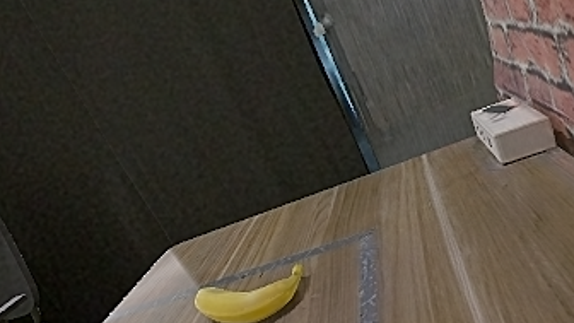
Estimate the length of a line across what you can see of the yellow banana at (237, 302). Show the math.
Physical size ≈ 12.1 cm
Endpoints: (201, 312), (297, 288)
Apparent size = sqrt((297 - 201)^2 + (312 - 288)^2) = 99 px
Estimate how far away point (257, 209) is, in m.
2.096
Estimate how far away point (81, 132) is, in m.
2.029
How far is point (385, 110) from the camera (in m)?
1.898
